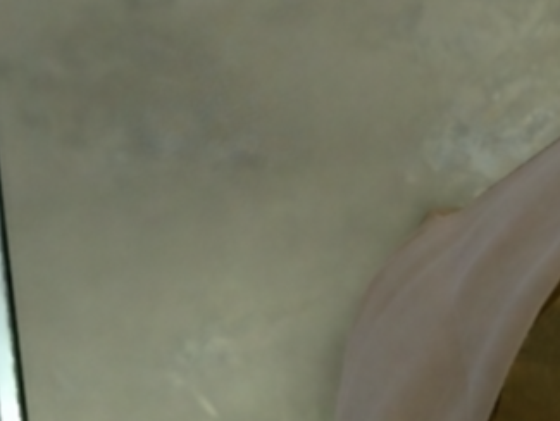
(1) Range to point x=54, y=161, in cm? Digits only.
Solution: 38.3
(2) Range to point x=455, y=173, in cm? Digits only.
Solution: 38.4
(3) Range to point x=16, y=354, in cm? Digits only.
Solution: 38.4
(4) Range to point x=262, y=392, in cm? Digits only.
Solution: 36.5
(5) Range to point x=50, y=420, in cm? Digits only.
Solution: 36.3
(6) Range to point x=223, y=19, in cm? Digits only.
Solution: 39.6
